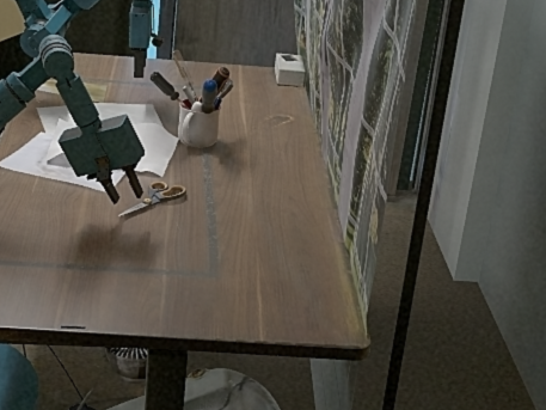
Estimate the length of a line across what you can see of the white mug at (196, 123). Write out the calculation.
Real size ≈ 9.1 cm
Endpoints: (179, 122), (218, 125)
Size in pixels = √((218 - 179)² + (125 - 122)²) = 39 px
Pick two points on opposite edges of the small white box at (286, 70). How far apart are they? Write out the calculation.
Real size ≈ 8.5 cm
Endpoints: (275, 70), (305, 70)
Size in pixels = 305 - 275 = 30 px
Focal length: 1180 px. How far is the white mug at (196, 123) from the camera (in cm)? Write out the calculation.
Distance = focal length × real size / size in pixels = 1180 × 9.1 / 39 = 275.3 cm
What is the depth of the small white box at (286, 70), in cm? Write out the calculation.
Distance = focal length × real size / size in pixels = 1180 × 8.5 / 30 = 334.3 cm
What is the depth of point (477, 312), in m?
3.92
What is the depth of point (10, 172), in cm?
251.2
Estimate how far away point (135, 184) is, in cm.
228.3
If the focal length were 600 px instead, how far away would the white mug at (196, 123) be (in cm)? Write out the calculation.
Distance = focal length × real size / size in pixels = 600 × 9.1 / 39 = 140.0 cm
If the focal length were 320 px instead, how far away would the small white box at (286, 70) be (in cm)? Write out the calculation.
Distance = focal length × real size / size in pixels = 320 × 8.5 / 30 = 90.7 cm
